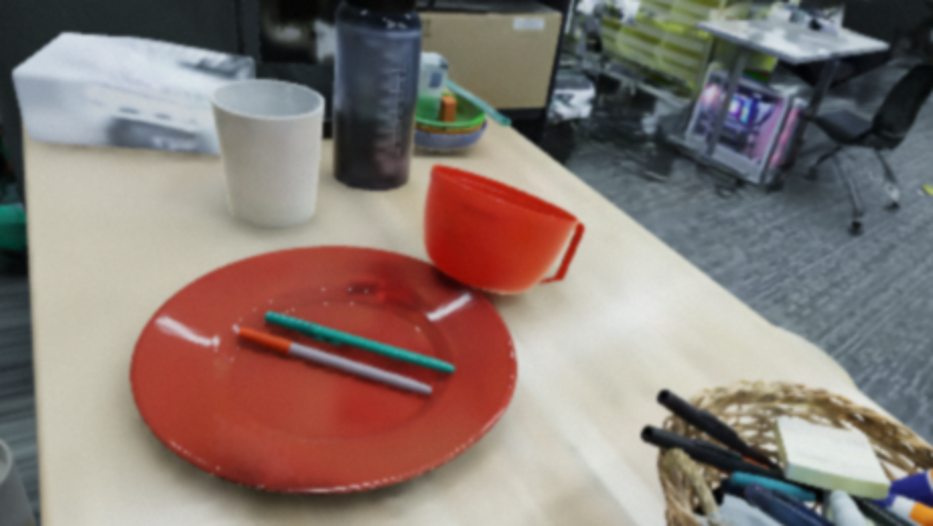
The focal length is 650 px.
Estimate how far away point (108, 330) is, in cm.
48.3
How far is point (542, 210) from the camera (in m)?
0.639
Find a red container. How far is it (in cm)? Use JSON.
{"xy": [518, 242], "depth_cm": 52.9}
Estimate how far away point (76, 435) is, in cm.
40.3
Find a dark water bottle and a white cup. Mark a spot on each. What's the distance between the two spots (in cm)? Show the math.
Dark water bottle: at (380, 84), depth: about 67.1 cm
White cup: at (284, 120), depth: about 57.0 cm
Gap across the image: about 8.6 cm
Depth gap = 67.1 - 57.0 = 10.1 cm
Distance = sqrt(gap across the image^2 + depth gap^2) = sqrt(8.6^2 + 10.1^2) = 13.3 cm
